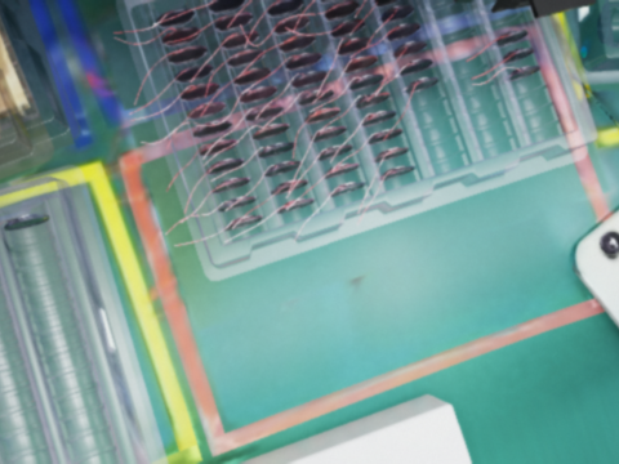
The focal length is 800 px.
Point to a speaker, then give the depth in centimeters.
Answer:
(214,107), 81.5 centimeters

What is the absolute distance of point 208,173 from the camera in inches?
32.00

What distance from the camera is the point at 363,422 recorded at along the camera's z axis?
796 millimetres

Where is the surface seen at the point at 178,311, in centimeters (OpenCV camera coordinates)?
(-13.2, 8.0, 81.7)

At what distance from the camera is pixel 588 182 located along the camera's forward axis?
34.25 inches

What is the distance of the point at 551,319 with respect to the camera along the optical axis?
852 millimetres

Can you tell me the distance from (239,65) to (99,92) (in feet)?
0.475

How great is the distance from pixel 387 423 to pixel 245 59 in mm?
388

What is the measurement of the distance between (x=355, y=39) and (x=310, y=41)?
0.049 meters

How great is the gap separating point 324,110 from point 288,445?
1.111 feet

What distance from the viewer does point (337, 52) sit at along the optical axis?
80.4 centimetres

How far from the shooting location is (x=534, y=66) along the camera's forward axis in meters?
0.832

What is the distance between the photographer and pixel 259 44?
79.7 cm

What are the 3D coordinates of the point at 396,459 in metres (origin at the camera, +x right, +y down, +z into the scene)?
(0.080, 0.209, 0.734)

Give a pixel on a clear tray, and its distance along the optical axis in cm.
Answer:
(35, 75), 78.0 cm

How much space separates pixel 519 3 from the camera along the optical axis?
72.6 cm
